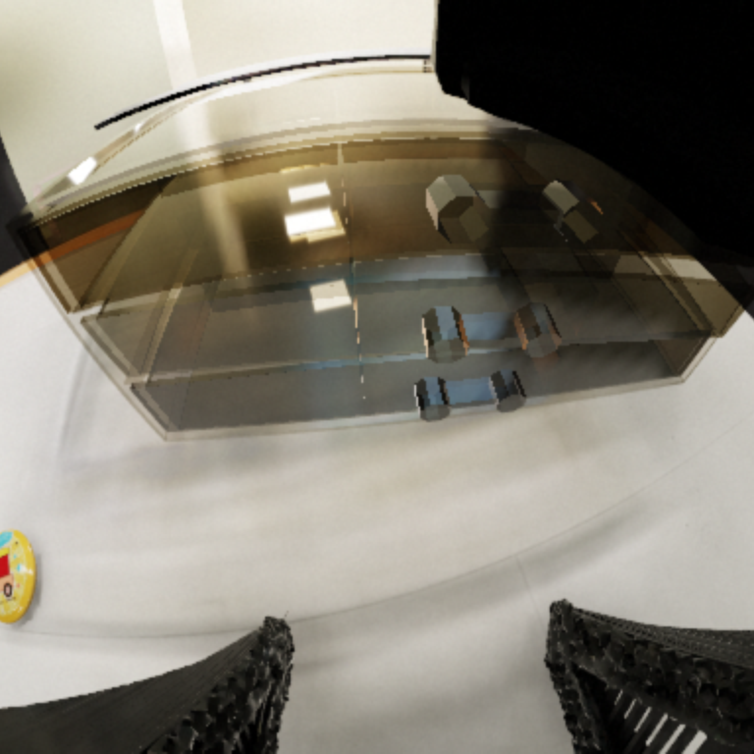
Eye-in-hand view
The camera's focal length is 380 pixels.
How far apart are the jaw tips and the surface at (22, 570), in centimetres?
About 15.1 centimetres.

How far apart are the jaw tips and the surface at (2, 560), in centimetres?
About 16.5 centimetres.

How far apart are the jaw tips and the surface at (32, 570), in centimetres?
About 14.7 centimetres.

